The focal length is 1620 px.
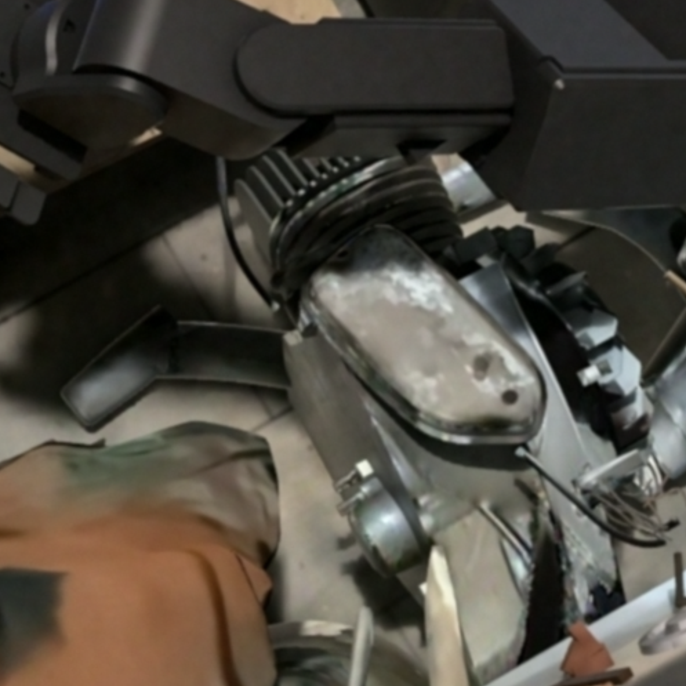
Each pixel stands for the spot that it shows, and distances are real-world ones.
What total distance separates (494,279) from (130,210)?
1.194 feet

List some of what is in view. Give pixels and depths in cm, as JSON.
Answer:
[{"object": "terracotta angular block", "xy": [584, 652], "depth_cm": 83.9}]

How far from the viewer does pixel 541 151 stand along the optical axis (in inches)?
32.39

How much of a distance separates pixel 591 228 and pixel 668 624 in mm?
569

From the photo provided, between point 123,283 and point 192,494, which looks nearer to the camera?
point 192,494

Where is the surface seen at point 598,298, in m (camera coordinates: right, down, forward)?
(0.174, -0.030, 1.098)

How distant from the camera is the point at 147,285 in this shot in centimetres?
127.6

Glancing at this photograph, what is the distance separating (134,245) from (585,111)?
54.6 cm

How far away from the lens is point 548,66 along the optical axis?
2.657 ft

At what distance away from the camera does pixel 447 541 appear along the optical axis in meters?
1.05

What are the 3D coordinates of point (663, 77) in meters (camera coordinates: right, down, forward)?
(0.164, -0.136, 0.829)

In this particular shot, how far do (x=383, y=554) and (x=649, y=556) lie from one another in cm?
31.9

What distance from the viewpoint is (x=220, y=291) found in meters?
1.28

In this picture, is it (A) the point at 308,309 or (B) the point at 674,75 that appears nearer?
(B) the point at 674,75

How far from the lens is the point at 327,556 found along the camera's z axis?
1.27 m

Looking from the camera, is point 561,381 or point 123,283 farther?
point 123,283

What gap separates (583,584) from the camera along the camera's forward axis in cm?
111.4

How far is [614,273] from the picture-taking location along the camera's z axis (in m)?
1.34
